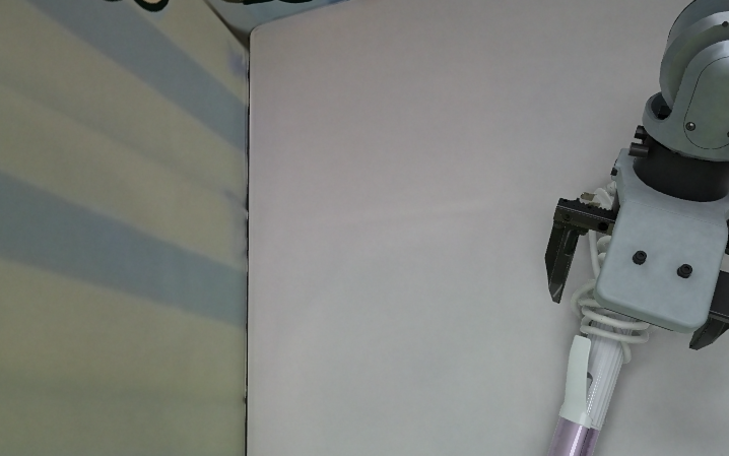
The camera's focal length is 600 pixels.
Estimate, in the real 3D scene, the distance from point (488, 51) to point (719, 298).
366 mm
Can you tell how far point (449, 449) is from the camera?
485 mm
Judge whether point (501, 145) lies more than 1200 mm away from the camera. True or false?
false
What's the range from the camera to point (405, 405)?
506 mm
